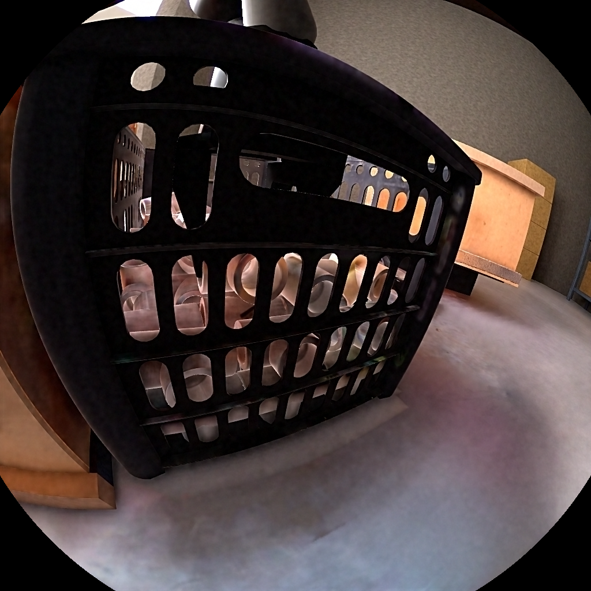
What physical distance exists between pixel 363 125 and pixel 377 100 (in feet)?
0.057

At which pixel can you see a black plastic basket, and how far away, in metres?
(62,277), 0.047 metres

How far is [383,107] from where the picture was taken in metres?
0.066

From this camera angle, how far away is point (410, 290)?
18.8 centimetres

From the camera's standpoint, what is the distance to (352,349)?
0.191 meters

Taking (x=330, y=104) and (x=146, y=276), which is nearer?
(x=330, y=104)

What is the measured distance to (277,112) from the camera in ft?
0.211

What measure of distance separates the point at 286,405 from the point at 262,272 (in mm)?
99

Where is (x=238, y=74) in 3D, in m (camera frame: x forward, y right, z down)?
(0.051, -0.018, -0.071)

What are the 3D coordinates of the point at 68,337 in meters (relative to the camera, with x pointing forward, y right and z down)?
(0.053, -0.076, 0.014)

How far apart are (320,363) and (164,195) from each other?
0.405ft

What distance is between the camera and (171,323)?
84 millimetres

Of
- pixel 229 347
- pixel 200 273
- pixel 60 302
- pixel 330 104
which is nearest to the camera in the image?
pixel 60 302

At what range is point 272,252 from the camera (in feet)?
0.302

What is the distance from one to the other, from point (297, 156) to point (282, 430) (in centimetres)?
17.5

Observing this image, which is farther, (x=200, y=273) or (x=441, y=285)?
(x=441, y=285)

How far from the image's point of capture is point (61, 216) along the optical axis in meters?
0.041

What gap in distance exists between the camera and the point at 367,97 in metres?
0.062
